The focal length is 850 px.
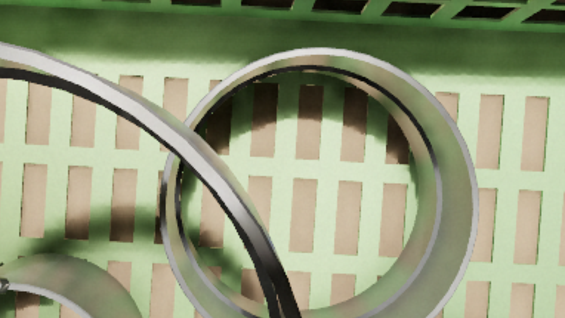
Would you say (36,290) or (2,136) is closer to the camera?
(36,290)

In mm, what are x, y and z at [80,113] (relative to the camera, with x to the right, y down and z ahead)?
(-76, -17, 317)

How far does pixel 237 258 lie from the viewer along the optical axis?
319mm

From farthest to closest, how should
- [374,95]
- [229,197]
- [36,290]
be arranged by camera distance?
[374,95] → [36,290] → [229,197]

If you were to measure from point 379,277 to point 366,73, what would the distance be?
0.297 ft

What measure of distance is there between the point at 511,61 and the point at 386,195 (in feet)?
0.222

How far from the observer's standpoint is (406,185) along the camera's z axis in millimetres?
325

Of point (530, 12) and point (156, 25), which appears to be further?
point (156, 25)

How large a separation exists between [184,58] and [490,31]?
114 millimetres

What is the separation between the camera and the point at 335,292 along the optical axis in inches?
12.80

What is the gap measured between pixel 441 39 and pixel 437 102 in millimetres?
79

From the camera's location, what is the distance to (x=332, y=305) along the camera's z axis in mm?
321

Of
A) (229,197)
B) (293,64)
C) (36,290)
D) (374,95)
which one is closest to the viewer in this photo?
(229,197)

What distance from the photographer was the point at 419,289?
0.900 ft

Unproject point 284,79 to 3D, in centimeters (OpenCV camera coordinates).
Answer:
(0.1, -3.0, 31.8)

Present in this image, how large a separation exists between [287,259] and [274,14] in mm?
91

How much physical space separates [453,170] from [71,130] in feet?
0.464

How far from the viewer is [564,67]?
325mm

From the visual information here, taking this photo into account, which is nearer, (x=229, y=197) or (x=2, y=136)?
(x=229, y=197)

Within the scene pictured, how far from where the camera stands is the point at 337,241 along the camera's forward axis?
32.5cm

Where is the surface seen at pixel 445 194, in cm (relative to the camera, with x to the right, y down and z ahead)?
(5.3, 1.1, 28.0)

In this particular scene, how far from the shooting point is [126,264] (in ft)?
1.049

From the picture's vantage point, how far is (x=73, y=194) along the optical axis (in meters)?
0.318
